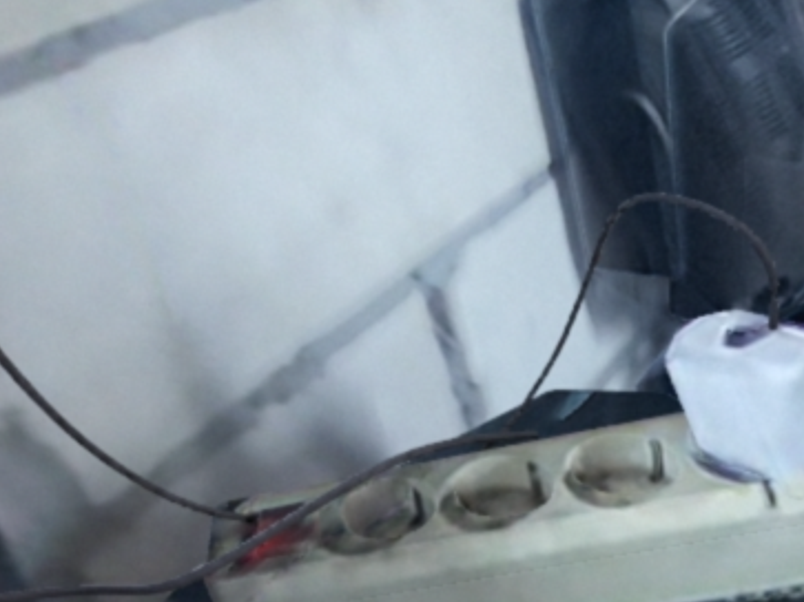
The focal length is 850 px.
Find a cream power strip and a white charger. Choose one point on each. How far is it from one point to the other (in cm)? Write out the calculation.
Cream power strip: pixel (313, 580), depth ≈ 29.7 cm
White charger: pixel (769, 379), depth ≈ 25.9 cm
Offset in the image plane ≈ 16.1 cm
Depth offset = 29.7 − 25.9 = 3.8 cm
Total distance = √(offset in the image plane² + depth offset²) = √(16.1² + 3.8²) = 16.5 cm
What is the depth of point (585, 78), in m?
0.692
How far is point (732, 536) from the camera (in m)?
0.274
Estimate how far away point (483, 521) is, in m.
0.291
